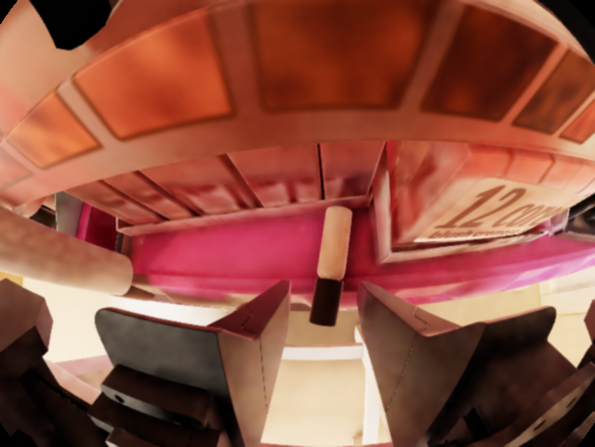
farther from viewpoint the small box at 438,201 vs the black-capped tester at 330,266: The black-capped tester.
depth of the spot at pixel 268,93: 3.6 cm.
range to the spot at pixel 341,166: 10.0 cm.
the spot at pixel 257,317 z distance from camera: 6.5 cm.
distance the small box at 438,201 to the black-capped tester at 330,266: 6.5 cm.
